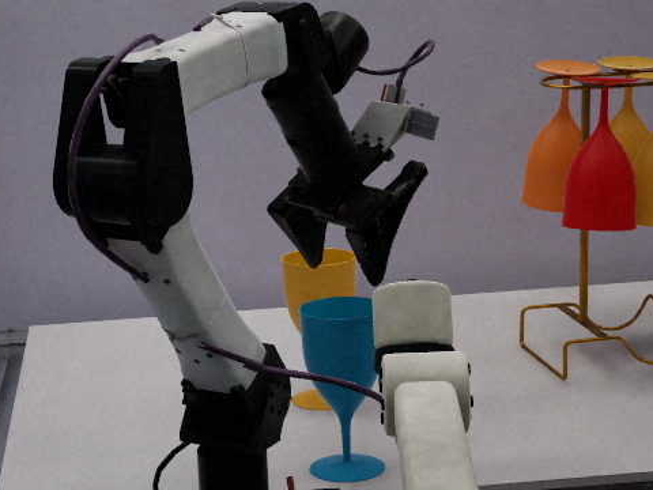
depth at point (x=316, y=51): 1.4 m
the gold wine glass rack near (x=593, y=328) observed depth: 1.8 m
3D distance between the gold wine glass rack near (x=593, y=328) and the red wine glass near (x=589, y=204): 0.2 m
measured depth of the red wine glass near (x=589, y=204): 1.7 m
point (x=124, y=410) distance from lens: 1.8 m
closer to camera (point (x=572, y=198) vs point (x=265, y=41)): Point (x=265, y=41)
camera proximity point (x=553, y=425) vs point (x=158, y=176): Point (x=158, y=176)
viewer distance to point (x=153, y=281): 1.3 m
